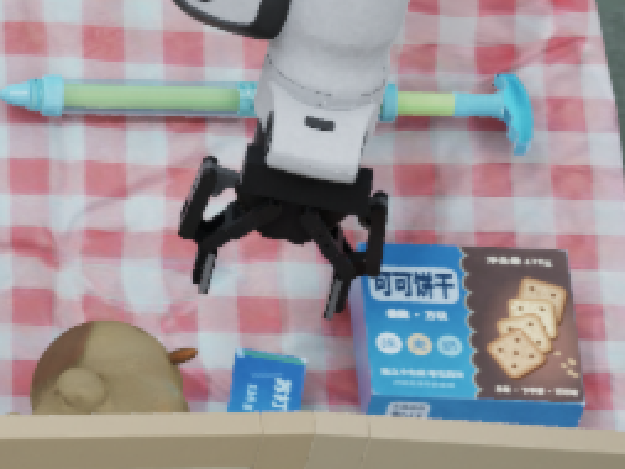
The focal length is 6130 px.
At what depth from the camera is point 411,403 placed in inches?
176.34

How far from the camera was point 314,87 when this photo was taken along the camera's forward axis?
13.997 ft

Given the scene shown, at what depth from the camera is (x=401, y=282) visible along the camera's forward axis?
14.832 ft

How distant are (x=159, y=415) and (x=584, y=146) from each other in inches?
53.57

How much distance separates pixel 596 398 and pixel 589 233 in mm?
146

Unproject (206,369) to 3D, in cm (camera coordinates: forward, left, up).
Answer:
(451.5, 7.8, -9.9)

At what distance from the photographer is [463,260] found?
454.0 centimetres

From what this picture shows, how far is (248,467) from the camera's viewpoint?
340.8 centimetres

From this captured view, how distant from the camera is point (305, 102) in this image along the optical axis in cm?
427.3

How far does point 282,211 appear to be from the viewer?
4.362 metres

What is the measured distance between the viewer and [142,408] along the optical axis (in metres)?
4.355

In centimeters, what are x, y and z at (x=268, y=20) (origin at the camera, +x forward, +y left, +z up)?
(425.0, 3.1, 14.8)
